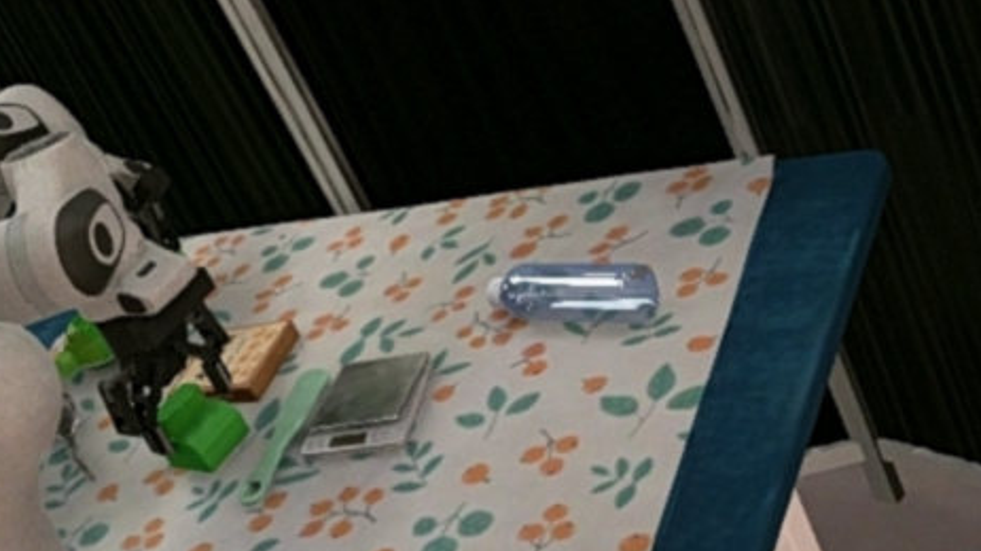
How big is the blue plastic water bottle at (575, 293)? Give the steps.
True span ≈ 15.9 cm
Opposite edges: (500, 293), (658, 293)
Span in pixels = 658 − 500 = 158 px
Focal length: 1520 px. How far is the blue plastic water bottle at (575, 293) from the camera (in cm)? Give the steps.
Distance from the camera = focal length × true span / span in pixels = 1520 × 15.9 / 158 = 153.0 cm
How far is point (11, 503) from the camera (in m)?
1.03
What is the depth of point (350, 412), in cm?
145.1
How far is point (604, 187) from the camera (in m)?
1.67
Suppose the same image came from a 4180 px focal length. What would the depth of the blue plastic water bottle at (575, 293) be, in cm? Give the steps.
Distance from the camera = focal length × true span / span in pixels = 4180 × 15.9 / 158 = 420.6 cm
